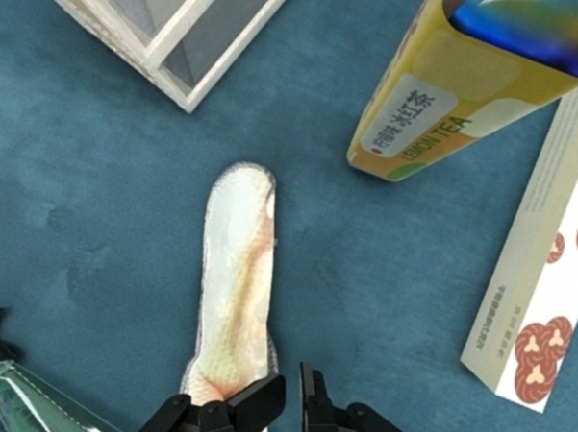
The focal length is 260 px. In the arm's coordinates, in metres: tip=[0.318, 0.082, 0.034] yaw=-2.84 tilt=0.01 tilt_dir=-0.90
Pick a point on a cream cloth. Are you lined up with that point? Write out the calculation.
Cream cloth: pixel (244, 355)
Going straight down, the gripper lands at: (293, 332)
Gap right in the image: about -0.040 m
Gap up in the image: about -0.010 m
Image right, in the arm's axes = (cos(yaw), sin(yaw)) = (cos(-2.84), sin(-2.84)) = (-0.955, -0.297)
Image up, in the arm's axes = (-sin(yaw), cos(yaw)) = (0.297, -0.955)
Move = gap right * image right + gap up * image up = -0.040 * (-0.955, -0.297) + (-0.010) * (0.297, -0.955) = (0.035, 0.021) m
New position = tip + move = (0.318, 0.082) + (0.035, 0.021) = (0.353, 0.103) m
Length of the move = sqrt(0.035^2 + 0.021^2) = 0.041 m
Lined up (within 0.02 m)? 0.041 >= 0.02, so no
